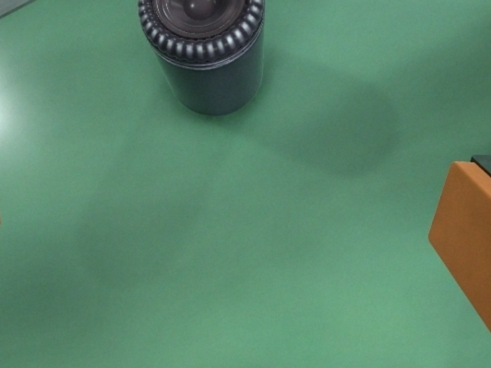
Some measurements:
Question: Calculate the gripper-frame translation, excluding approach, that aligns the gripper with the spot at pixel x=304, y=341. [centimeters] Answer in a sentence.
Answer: Go 4.9 cm right and 17.2 cm down.

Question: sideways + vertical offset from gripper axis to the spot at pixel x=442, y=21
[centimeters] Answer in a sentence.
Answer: Move 14.2 cm right and 1.6 cm down.

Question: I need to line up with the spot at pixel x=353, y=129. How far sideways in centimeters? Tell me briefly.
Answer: Looks like 8.3 cm right.

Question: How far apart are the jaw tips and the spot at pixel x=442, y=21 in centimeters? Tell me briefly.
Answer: About 29.0 cm.

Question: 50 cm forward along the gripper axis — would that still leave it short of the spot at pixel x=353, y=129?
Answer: no

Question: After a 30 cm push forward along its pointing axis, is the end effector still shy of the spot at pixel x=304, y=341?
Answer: no

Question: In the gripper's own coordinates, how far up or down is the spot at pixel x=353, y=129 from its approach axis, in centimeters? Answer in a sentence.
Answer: It's 7.4 cm down in the gripper's frame.

